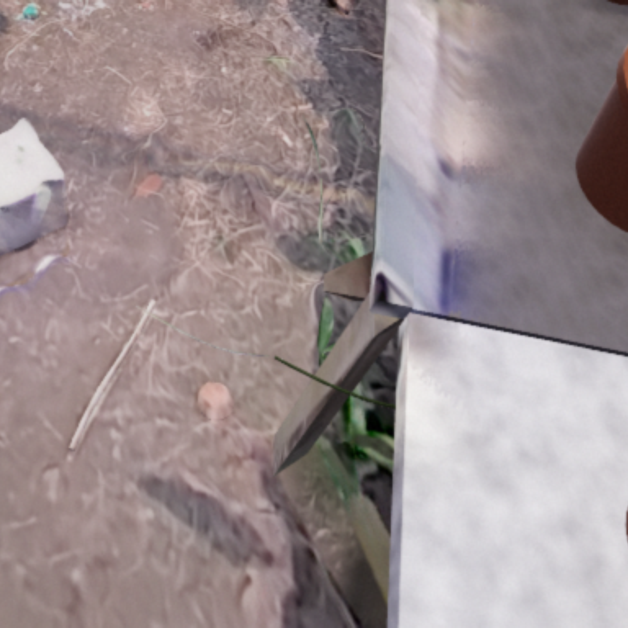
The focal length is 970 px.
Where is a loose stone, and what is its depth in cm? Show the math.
Pixel: (219, 401)
Edge pixels: (215, 382), (215, 420)
Size in pixels = 420 - 382 = 38 px
Physical size ~ 4.9 cm
Depth = focal length * physical size / size in pixels = 970 * 4.9 / 38 = 125.1 cm
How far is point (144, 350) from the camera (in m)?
1.235
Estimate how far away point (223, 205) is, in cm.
137.0
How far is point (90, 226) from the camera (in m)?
1.295
